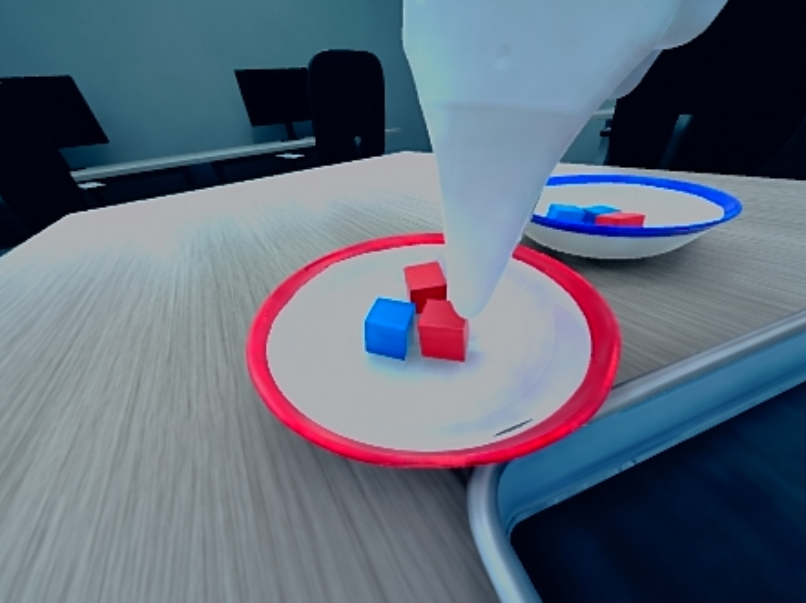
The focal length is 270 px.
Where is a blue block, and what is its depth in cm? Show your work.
Location: (394, 334)
Opposite edges: (383, 355), (394, 300)
Apparent size = √((394 − 383)² + (355 − 300)²) = 56 px
True size ≈ 2.6 cm
Depth = focal length × true size ÷ apparent size = 270 × 2.6 ÷ 56 = 12.5 cm
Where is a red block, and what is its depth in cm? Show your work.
Location: (444, 323)
Opposite edges: (440, 358), (446, 300)
Apparent size = √((446 − 440)² + (358 − 300)²) = 58 px
True size ≈ 2.6 cm
Depth = focal length × true size ÷ apparent size = 270 × 2.6 ÷ 58 = 12.1 cm
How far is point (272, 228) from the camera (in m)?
0.336
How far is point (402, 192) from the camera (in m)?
0.425
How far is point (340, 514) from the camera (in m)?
0.086
